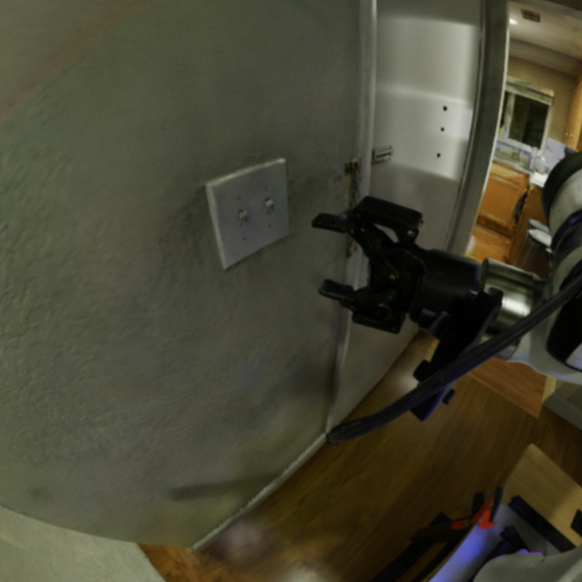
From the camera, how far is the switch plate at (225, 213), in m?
About 0.346 m
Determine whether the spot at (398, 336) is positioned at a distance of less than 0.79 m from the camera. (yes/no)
No
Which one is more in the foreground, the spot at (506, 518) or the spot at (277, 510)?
The spot at (506, 518)
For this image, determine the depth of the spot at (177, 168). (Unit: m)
About 0.276 m
